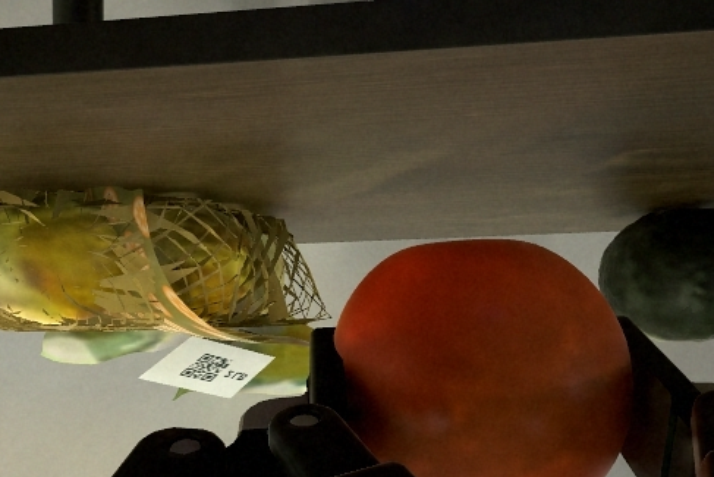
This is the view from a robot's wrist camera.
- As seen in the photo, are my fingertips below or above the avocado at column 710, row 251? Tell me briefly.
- The fingertips appear below the avocado at column 710, row 251 in the photo.
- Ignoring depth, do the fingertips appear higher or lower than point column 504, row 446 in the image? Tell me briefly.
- The fingertips are higher in the image.
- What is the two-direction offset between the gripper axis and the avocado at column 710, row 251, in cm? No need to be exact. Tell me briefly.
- Move the gripper 14 cm right and 3 cm down.
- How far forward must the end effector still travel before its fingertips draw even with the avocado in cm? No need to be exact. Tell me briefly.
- I'd say 16 cm.
